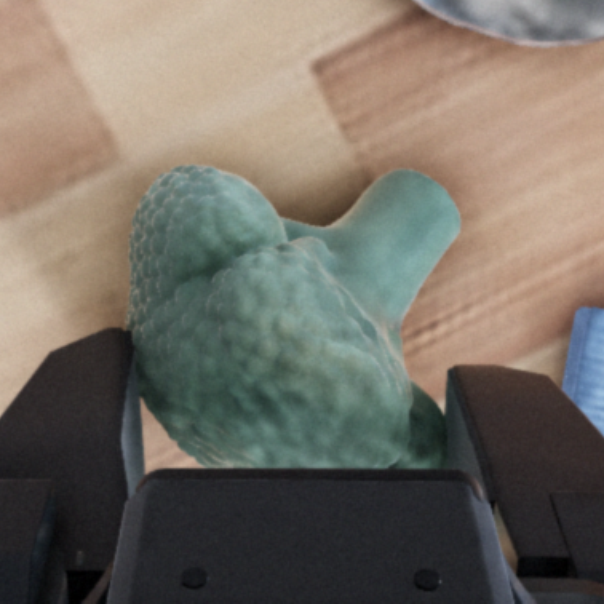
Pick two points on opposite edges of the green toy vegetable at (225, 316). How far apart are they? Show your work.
Real span ~ 3.8 cm
Opposite edges: (126, 315), (403, 319)
Apparent span = sqrt((403 - 126)**2 + (319 - 315)**2) = 277 px
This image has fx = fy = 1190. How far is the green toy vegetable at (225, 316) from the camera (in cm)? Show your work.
Distance = focal length * real span / apparent span = 1190 * 3.8 / 277 = 16.3 cm
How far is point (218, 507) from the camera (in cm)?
9.0
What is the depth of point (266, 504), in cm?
9.1
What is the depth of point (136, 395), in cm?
16.0
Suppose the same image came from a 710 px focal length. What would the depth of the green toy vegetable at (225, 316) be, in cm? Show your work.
Distance = focal length * real span / apparent span = 710 * 3.8 / 277 = 9.7 cm
